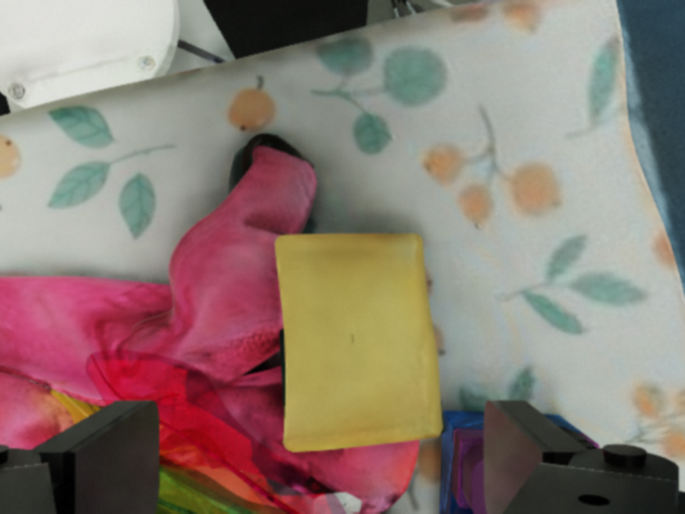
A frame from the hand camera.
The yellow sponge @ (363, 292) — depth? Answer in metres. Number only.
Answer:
0.304
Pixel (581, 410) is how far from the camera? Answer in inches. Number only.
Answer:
14.0
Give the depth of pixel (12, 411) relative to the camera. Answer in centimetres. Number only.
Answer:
29.6
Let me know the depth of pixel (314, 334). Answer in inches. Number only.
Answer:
11.7
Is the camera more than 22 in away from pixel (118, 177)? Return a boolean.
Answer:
False
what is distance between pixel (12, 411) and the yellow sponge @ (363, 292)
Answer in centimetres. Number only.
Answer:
16.5
